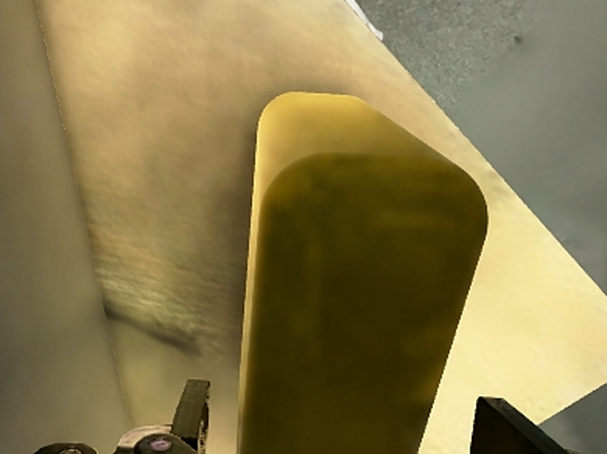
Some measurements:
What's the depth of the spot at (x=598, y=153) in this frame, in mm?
1247 mm
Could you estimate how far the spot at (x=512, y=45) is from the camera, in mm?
1139 mm
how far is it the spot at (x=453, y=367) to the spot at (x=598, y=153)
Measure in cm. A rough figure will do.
110 cm
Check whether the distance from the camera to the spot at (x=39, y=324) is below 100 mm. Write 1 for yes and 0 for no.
0
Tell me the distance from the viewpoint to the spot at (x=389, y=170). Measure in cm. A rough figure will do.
12 cm
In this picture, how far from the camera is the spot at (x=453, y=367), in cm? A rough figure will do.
34 cm
